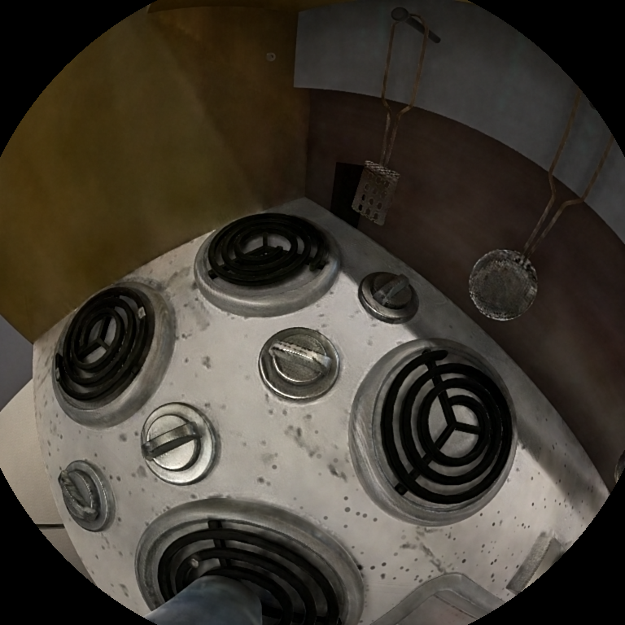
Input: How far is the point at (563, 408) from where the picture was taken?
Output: 12.4 centimetres
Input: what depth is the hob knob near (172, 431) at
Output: 10.3 centimetres
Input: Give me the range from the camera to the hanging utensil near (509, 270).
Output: 9.9 centimetres
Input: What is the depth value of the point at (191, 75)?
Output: 10.7 centimetres
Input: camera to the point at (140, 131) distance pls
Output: 11.7 centimetres
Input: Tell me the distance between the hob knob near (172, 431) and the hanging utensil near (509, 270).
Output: 20.3 centimetres
